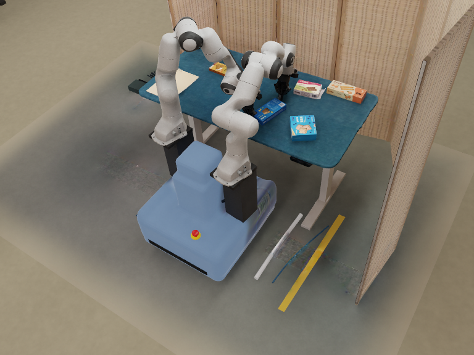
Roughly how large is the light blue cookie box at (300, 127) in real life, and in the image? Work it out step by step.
Physical size ≈ 14.9 cm
Edge pixels: (290, 128), (315, 127)
Size in pixels = √((315 - 290)² + (128 - 127)²) = 25 px
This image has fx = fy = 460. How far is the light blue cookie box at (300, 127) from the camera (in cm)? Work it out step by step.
Distance from the camera = focal length × physical size / size in pixels = 460 × 14.9 / 25 = 274.2 cm
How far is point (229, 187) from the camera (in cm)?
247.1
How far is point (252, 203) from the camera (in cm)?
276.9
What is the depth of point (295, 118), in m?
2.737
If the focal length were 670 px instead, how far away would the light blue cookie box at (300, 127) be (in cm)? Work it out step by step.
Distance from the camera = focal length × physical size / size in pixels = 670 × 14.9 / 25 = 399.3 cm
